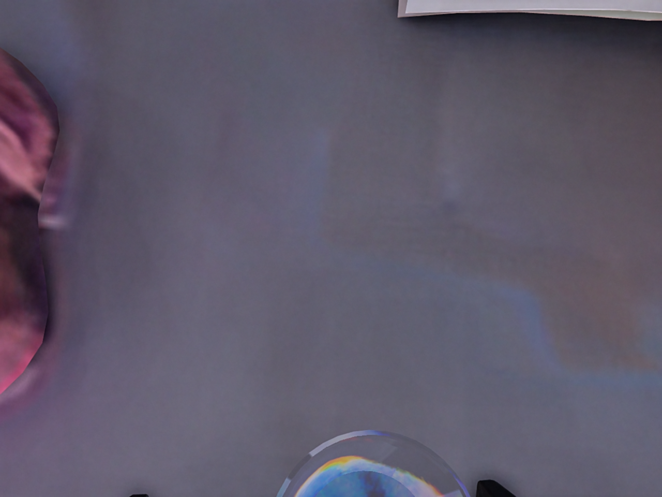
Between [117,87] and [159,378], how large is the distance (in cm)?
8.9

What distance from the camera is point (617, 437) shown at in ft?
0.421

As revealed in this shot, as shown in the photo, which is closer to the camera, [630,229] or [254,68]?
[630,229]

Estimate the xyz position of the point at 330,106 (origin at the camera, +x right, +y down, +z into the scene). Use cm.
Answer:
(0.0, -4.1, 16.6)

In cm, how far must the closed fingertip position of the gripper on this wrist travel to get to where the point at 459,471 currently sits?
3.8

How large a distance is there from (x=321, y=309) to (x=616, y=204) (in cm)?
8.5

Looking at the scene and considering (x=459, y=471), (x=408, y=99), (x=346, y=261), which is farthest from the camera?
(x=408, y=99)

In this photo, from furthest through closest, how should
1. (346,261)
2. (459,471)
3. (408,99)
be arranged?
(408,99) > (346,261) > (459,471)

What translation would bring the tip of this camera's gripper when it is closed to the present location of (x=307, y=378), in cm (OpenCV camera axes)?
(-0.3, -1.8, 3.0)

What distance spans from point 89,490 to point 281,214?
0.256ft

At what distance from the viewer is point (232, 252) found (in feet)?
0.481

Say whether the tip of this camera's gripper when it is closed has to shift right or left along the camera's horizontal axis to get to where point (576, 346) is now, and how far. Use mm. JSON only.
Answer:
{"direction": "right", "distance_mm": 62}

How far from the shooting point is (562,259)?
0.481 ft

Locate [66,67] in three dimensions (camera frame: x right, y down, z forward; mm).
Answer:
(-80, -55, 172)

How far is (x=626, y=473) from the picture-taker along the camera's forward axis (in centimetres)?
12.5

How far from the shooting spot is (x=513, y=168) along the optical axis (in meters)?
0.158

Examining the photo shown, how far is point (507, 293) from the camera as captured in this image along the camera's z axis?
0.143 metres

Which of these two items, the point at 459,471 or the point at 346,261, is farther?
the point at 346,261

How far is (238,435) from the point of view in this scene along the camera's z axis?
0.419 feet

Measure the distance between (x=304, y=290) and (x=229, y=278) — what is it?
1.9 centimetres

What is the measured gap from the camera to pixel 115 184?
0.508 feet

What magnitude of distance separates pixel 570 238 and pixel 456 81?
0.190 ft

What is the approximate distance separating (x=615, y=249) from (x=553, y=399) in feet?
0.146

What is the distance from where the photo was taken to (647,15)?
16.3 cm

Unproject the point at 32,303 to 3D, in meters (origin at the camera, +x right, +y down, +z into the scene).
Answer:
(-0.063, 0.012, 0.121)

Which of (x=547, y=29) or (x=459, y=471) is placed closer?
(x=459, y=471)
